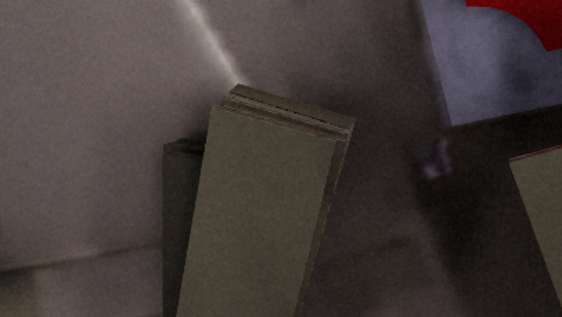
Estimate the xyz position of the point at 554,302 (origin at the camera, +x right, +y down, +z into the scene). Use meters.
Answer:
(0.094, 0.050, 0.342)

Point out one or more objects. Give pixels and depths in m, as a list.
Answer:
- grey strip (240, 277): 0.321 m

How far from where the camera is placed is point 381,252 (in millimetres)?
349

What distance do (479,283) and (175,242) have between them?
10.7 cm

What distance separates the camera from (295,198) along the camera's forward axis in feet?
0.997

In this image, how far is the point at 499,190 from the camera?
1.076 feet

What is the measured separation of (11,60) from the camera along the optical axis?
34.9 centimetres

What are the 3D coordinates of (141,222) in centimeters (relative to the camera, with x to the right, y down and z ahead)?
(-5.1, 2.4, 36.7)

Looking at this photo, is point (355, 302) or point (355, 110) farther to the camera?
point (355, 302)

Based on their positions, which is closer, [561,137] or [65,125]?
[561,137]

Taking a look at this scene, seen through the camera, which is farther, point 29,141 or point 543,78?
point 29,141

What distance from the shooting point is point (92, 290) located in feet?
1.267

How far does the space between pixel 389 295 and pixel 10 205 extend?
147 millimetres

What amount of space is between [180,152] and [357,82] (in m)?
0.064

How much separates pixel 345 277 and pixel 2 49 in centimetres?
14.6

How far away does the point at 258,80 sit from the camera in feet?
1.084

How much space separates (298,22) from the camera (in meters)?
0.318

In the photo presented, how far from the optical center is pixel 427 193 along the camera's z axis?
33.4 cm
